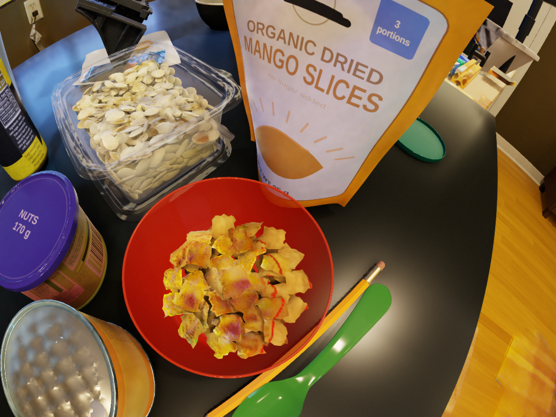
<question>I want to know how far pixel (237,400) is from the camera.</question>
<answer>~13.1 cm.</answer>
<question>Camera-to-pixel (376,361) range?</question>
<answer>~15.9 cm.</answer>
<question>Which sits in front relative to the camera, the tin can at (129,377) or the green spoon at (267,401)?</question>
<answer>The tin can.</answer>
